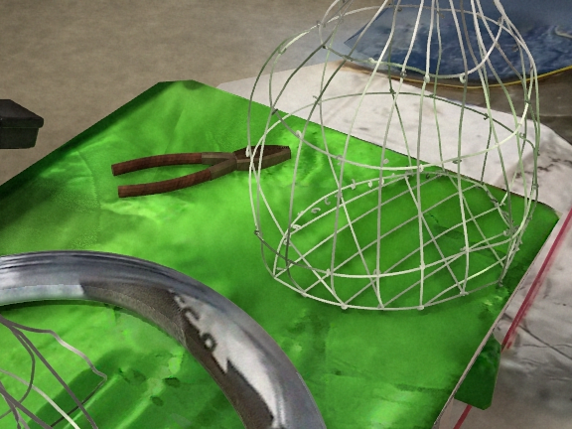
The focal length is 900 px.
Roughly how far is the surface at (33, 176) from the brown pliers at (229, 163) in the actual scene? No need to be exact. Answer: 20 centimeters
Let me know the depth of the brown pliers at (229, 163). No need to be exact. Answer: 94 centimeters
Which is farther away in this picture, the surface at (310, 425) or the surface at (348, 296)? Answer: The surface at (348, 296)
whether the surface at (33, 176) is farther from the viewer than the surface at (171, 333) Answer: Yes
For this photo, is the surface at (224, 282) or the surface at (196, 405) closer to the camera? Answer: The surface at (196, 405)
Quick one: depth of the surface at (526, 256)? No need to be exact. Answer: 85 centimeters
